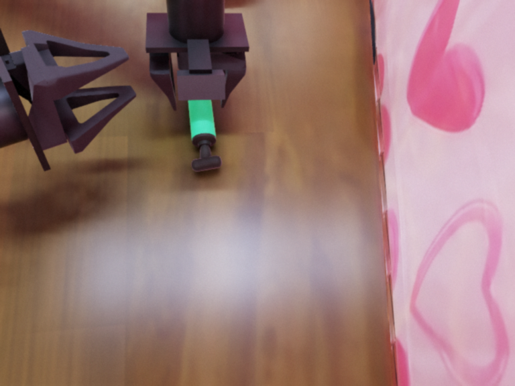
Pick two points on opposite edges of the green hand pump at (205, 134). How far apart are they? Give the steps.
True size ≈ 2.9 cm
Edge pixels: (191, 136), (215, 134)
Size in pixels = √((215 − 191)² + (136 − 134)²) = 24 px
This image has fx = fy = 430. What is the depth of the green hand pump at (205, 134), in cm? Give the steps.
Distance = focal length × true size / size in pixels = 430 × 2.9 / 24 = 52.0 cm
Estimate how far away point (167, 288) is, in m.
0.462
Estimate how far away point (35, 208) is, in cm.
47.9
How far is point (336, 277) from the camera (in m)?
0.489
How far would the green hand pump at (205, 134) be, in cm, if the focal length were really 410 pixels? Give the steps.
Distance = focal length × true size / size in pixels = 410 × 2.9 / 24 = 49.5 cm
